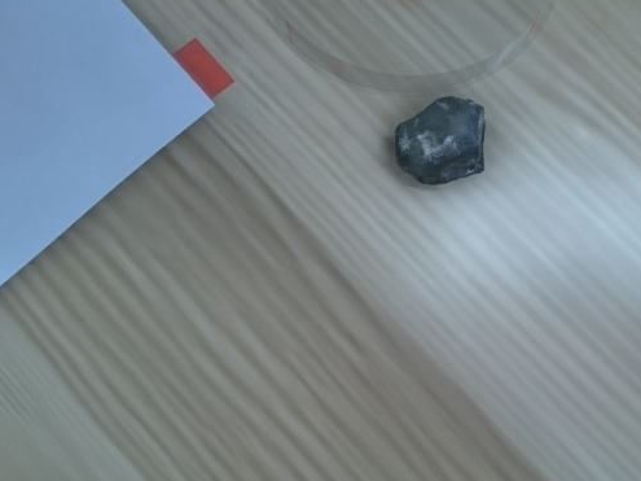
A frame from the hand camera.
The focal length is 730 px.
Operator: What's the depth to pixel (383, 231), in m? Format: JSON
Robot: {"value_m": 0.22}
Operator: How far does the camera sit from pixel (281, 116), in m? Format: JSON
Robot: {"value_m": 0.22}
Operator: Camera-to-dark grey mineral @ (429, 156) range, in m? Format: JSON
Robot: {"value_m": 0.21}
Operator: Give the depth of pixel (637, 27) relative to the camera. Measure in m. Format: JSON
Robot: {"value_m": 0.23}
Operator: How much distance separates the camera from pixel (606, 5), in m? Format: JSON
Robot: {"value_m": 0.23}
Operator: I need to know if pixel (596, 18) is closer than 0.5 m to the camera. Format: JSON
Robot: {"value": true}
Operator: Distance, pixel (281, 121) to pixel (596, 18), in m? Format: JSON
Robot: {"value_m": 0.10}
Operator: What distance separates pixel (281, 121) from the camera, in m? Format: JSON
Robot: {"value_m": 0.22}
